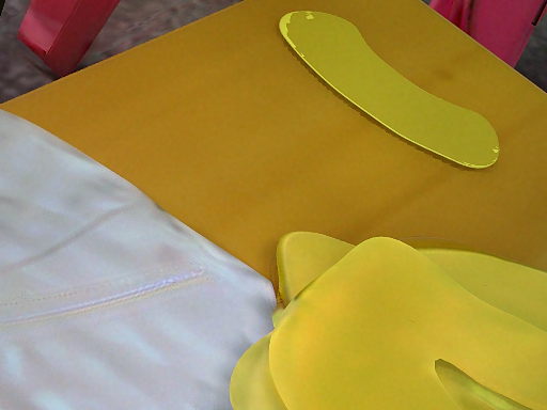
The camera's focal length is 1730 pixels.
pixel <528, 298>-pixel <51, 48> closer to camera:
pixel <528, 298>
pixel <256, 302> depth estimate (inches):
21.3
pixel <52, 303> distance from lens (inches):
20.1
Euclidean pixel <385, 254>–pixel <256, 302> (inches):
1.9
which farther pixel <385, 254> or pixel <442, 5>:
pixel <442, 5>
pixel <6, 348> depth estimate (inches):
19.3
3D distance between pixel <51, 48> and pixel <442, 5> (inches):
14.7
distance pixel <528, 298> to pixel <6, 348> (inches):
7.3
